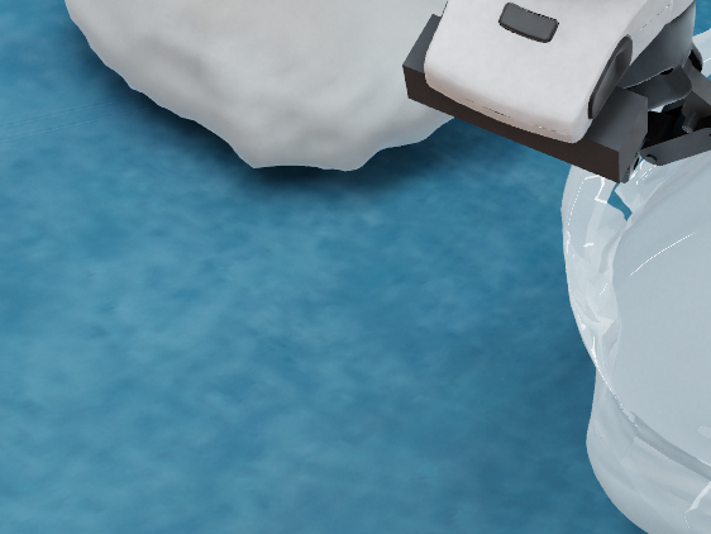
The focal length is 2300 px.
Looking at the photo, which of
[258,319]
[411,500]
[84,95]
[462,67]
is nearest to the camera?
[462,67]

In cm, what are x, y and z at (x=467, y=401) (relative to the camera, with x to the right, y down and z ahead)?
(5.2, 6.3, 107.5)

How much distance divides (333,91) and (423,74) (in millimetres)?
247

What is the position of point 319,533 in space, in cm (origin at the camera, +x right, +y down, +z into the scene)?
(-1.6, 11.8, 102.1)

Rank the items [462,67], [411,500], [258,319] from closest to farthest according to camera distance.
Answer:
[462,67] < [411,500] < [258,319]

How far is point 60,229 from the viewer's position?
44.76 inches

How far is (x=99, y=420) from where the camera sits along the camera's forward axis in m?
1.06

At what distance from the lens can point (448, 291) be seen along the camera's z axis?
112.1 cm

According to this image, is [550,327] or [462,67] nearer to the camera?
[462,67]

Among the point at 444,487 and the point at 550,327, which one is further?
the point at 550,327

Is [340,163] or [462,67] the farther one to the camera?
[340,163]

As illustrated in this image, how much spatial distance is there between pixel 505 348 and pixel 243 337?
12.5 cm

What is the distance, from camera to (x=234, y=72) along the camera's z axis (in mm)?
1113

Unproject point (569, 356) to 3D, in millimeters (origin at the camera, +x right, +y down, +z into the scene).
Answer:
(102, 43, 1097)

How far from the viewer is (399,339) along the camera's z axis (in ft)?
3.60

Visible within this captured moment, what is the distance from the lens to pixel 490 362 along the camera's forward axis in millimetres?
1092

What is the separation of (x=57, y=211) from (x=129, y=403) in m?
0.13

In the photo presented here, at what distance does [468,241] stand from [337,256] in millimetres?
67

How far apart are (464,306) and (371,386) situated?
2.72 inches

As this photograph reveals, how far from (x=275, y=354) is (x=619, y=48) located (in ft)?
1.04

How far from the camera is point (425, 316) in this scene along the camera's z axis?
3.640 ft

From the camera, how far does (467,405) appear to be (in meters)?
1.07

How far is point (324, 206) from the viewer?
115.6 cm
